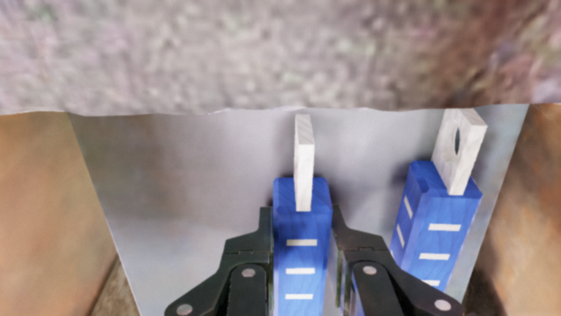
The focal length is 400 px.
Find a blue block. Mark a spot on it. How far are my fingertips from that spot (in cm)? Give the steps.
Where the fingertips would meet: pixel (298, 226), depth ≈ 16.7 cm
Blue block: pixel (444, 181), depth ≈ 13.9 cm
Forward = object depth − fingertip depth = 13.9 − 16.7 = -2.8 cm
Right of the fingertips ≈ 4.9 cm
Down from the fingertips ≈ -2.0 cm
Total distance = √(forward² + right² + down²) = √((-2.8)² + 4.9² + (-2.0)²) = 6.0 cm
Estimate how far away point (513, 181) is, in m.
0.24
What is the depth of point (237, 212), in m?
0.17
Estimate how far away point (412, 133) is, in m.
0.15
